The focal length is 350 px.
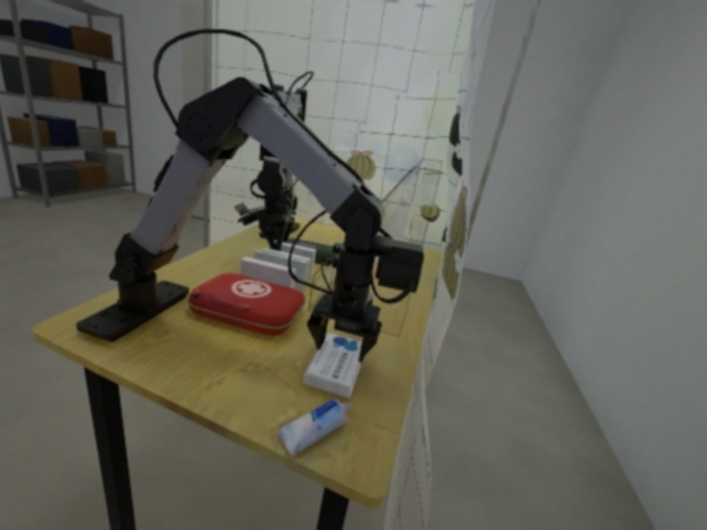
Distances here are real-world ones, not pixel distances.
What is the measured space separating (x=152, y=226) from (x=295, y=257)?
35.0 cm

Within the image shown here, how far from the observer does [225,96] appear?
43.9 centimetres

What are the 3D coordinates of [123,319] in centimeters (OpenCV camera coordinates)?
(-39.8, 9.4, 58.1)

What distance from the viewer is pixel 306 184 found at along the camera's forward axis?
0.484m

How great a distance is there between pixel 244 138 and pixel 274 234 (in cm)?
37.7

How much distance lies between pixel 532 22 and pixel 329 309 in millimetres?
1210

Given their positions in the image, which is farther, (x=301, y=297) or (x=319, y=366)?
(x=301, y=297)

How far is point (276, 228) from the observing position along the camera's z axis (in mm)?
824

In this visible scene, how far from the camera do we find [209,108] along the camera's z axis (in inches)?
17.61

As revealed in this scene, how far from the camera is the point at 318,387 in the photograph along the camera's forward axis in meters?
0.536

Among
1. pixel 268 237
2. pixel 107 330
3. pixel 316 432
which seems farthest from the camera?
pixel 268 237

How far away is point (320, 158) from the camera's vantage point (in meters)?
0.470

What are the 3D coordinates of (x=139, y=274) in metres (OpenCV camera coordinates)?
(-0.361, 0.016, 0.568)

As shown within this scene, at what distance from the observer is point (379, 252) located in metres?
0.521

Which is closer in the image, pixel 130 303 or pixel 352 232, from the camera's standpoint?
pixel 352 232

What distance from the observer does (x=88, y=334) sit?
21.47 inches

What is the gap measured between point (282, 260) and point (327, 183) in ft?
1.235

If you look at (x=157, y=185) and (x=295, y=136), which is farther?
(x=157, y=185)

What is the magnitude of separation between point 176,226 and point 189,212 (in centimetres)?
3.1

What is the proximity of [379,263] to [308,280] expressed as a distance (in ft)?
1.320

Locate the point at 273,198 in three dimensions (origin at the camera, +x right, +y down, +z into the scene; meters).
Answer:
(-0.190, -0.158, 0.811)

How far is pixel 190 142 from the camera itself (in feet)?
1.531

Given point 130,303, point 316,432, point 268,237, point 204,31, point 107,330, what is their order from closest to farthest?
point 316,432
point 204,31
point 107,330
point 130,303
point 268,237
